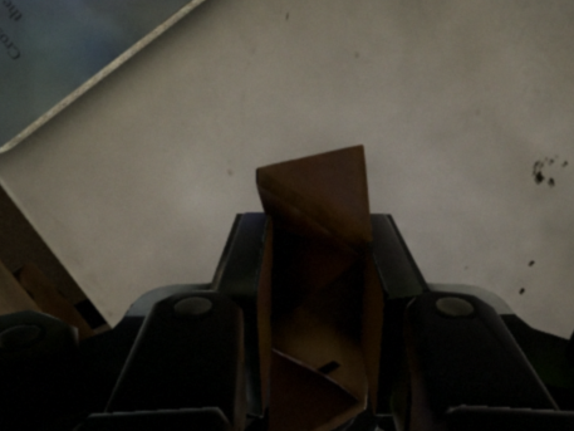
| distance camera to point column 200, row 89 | 175 millimeters |
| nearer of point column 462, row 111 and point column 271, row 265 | point column 271, row 265 |
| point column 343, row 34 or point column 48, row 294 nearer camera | point column 343, row 34 |
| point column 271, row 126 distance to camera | 179 millimeters |
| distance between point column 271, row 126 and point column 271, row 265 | 91 millimeters |
